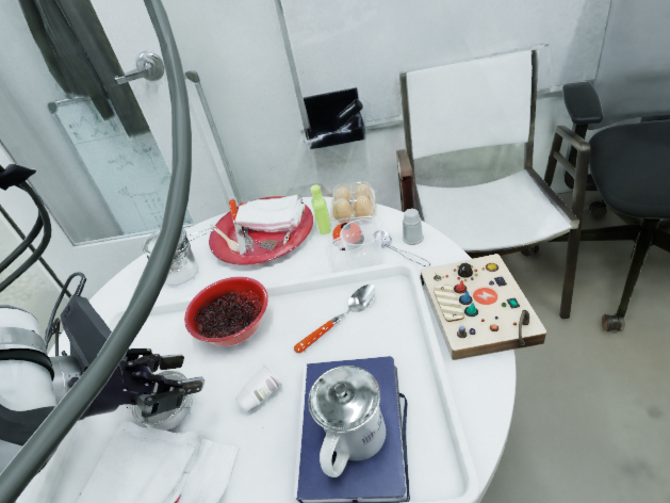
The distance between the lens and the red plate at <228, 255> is 1.0 m.
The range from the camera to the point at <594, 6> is 1.5 m.
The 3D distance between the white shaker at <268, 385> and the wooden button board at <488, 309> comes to 0.4 m.
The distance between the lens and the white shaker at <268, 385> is 0.7 m.
